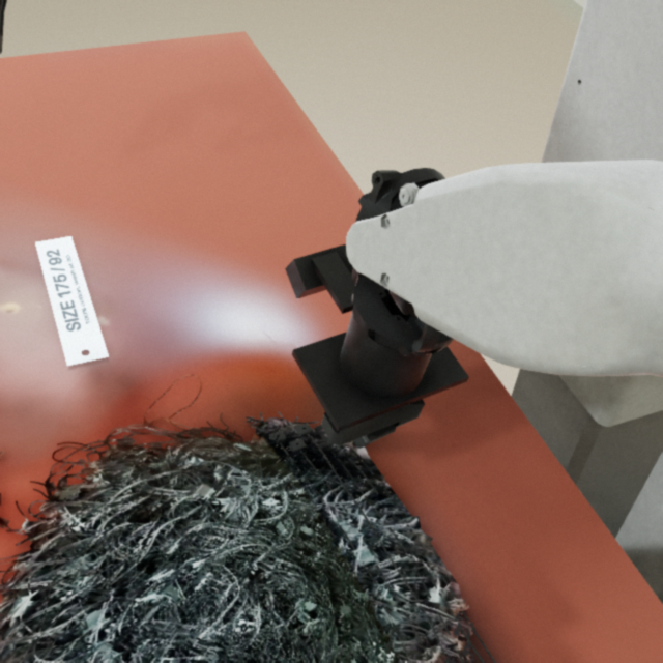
Is pixel (582, 377) set back farther from the camera than pixel (197, 561)? (Y/N)
=> Y
how far between pixel (97, 487) and pixel (582, 377)
Measure in cm. Digits only.
=> 41.3
Find the real distance, not the image one, between pixel (6, 639) and pixel (613, 195). Measure in cm. Digits only.
=> 43.9
What depth would a depth sensor at the camera report for pixel (6, 639)? Measure in cm. Digits only.
=> 52.8
What is the depth value of pixel (613, 195)? Measure in cm. Digits only.
=> 33.4
How far into the scene is pixel (637, 229), counting from the camera? Measure in cm. Digits only.
=> 32.8
Report the depth value at pixel (97, 487). Measure in cm. Digits only.
=> 60.7
distance camera pixel (4, 634)
Measure in cm. Digits only.
=> 52.9
